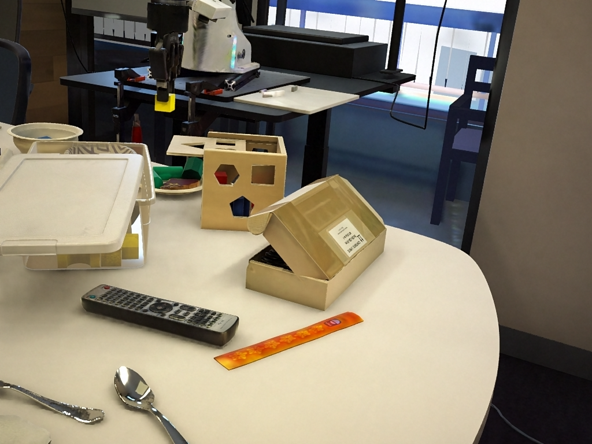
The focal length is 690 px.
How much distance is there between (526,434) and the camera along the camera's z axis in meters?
1.962

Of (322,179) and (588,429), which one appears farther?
(588,429)

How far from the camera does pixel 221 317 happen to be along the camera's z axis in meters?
0.847

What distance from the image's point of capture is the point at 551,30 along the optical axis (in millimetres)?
2041

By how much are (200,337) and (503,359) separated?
1770 mm

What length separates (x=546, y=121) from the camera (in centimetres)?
211.6

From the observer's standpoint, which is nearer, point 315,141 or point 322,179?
point 322,179

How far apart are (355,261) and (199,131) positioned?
25.14 inches

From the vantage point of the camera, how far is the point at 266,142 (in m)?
1.274

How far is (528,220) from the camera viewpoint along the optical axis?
87.46 inches

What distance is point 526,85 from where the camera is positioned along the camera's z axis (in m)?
2.114

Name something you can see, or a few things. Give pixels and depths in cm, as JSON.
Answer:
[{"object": "orange strip", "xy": [308, 333], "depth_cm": 86.5}, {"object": "wooden shape sorter cube", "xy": [215, 207], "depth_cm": 117.4}, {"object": "white bin lid", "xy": [64, 214], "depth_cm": 87.3}, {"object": "black box", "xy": [269, 50], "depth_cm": 214.0}, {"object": "remote control", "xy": [135, 312], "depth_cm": 84.3}, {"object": "white rectangular board", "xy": [291, 99], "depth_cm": 156.8}]

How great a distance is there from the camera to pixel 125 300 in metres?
0.868

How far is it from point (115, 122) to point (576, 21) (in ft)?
4.441

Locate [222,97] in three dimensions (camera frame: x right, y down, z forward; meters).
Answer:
(-0.162, -0.274, 1.511)

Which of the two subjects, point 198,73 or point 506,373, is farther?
point 506,373

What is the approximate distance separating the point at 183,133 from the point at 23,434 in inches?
38.13

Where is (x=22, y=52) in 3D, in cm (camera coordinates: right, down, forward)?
(-78.5, -48.8, 197.3)
